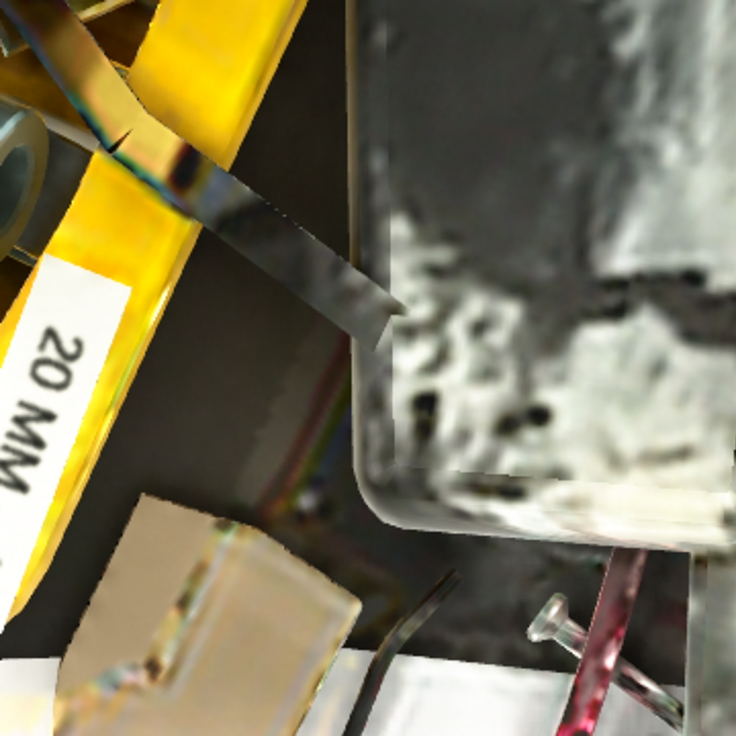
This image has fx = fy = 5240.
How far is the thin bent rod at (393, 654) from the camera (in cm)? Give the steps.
Actual span ≈ 2.4 cm
Opposite edges: (343, 730), (452, 568)
Apparent span = sqrt((452 - 343)^2 + (730 - 568)^2) = 195 px
Depth = focal length * actual span / apparent span = 5240 * 2.4 / 195 = 64.5 cm
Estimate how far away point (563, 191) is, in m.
0.603
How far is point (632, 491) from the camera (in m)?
0.598
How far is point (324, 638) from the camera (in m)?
0.637
